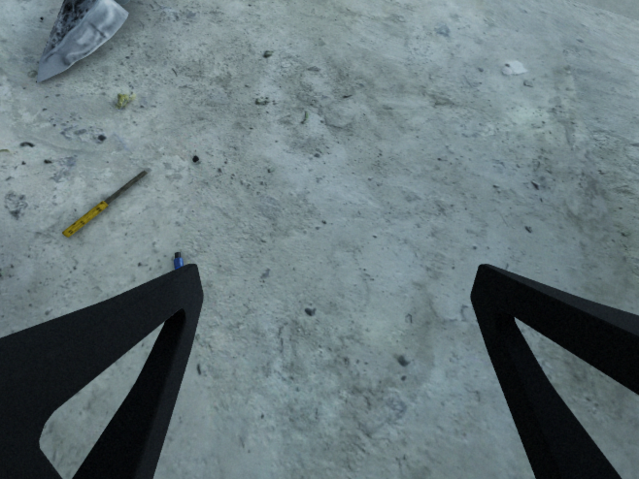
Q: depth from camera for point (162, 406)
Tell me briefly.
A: Looks like 8.5 centimetres.
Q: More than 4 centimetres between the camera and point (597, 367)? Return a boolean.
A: true
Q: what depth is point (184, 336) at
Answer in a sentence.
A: It's roughly 9.6 centimetres from the lens.
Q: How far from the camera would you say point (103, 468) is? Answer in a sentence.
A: I'd estimate 7.5 centimetres.
